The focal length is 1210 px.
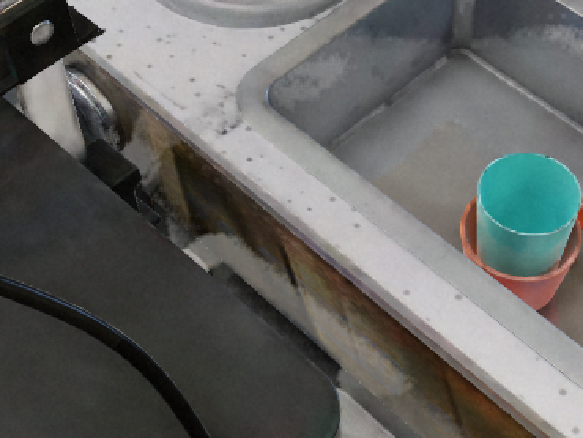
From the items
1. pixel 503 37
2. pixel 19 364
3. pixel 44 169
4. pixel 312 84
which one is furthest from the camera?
pixel 503 37

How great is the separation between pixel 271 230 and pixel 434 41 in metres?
0.18

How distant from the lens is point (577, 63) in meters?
0.64

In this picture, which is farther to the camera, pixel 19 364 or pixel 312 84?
pixel 312 84

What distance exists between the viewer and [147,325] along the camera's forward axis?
14.12 inches

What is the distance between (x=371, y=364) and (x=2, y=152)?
24.6 cm

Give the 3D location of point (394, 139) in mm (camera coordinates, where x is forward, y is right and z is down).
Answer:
(666, 57, -44)

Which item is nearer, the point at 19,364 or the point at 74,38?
the point at 19,364

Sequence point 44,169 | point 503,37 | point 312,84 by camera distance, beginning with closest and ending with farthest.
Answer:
point 44,169
point 312,84
point 503,37

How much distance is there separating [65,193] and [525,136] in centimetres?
34.3

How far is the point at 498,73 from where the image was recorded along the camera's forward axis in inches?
27.25

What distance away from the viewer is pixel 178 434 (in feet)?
1.11

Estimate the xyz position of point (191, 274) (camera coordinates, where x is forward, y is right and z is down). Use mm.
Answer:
(368, -30, 17)

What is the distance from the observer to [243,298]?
68.4 cm

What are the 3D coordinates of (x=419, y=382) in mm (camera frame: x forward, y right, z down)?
(552, 59, 74)

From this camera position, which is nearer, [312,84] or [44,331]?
[44,331]

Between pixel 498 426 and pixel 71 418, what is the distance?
0.759 feet

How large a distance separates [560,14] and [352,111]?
4.86 inches

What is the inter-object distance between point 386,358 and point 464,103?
182mm

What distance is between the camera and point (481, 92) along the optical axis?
0.69 m

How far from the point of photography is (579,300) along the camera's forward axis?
1.967 feet

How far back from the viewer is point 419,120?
0.67m

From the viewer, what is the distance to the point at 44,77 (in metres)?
0.41
